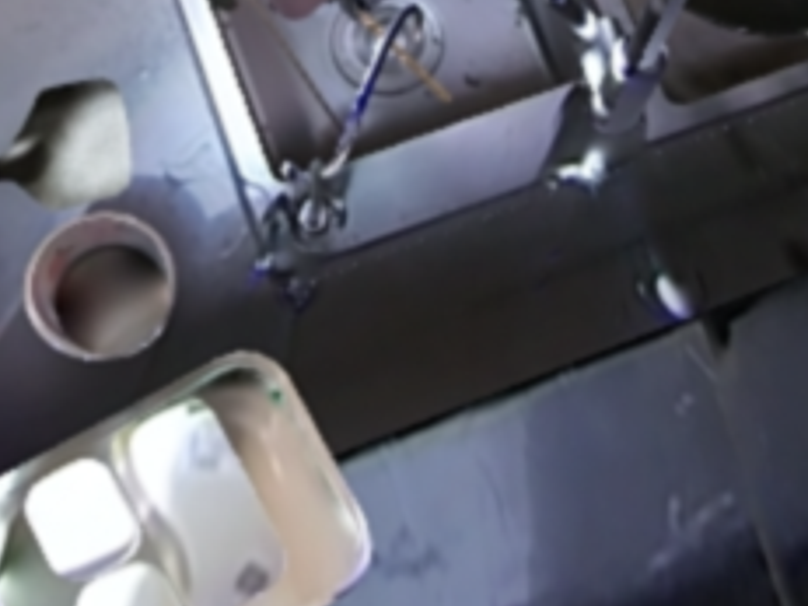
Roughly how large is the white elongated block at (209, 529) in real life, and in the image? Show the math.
Actual size ≈ 14.2 cm
Opposite edges: (152, 413), (246, 602)
Size in pixels = sqrt((246 - 152)^2 + (602 - 413)^2) = 211 px
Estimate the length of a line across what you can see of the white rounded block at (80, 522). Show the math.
Actual size ≈ 6.1 cm
Opposite edges: (40, 542), (125, 500)
Size in pixels = sqrt((125 - 40)^2 + (542 - 500)^2) = 95 px
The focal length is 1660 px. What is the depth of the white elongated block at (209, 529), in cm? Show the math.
Distance = focal length * actual size / size in pixels = 1660 * 14.2 / 211 = 111.7 cm
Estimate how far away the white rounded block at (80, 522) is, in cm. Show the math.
Distance = focal length * actual size / size in pixels = 1660 * 6.1 / 95 = 106.6 cm
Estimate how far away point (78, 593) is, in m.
1.129
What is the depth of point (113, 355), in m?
1.248
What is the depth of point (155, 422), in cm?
113.7
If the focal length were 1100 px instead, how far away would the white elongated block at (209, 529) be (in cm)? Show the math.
Distance = focal length * actual size / size in pixels = 1100 * 14.2 / 211 = 74.0 cm
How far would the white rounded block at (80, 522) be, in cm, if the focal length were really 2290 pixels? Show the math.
Distance = focal length * actual size / size in pixels = 2290 * 6.1 / 95 = 147.0 cm
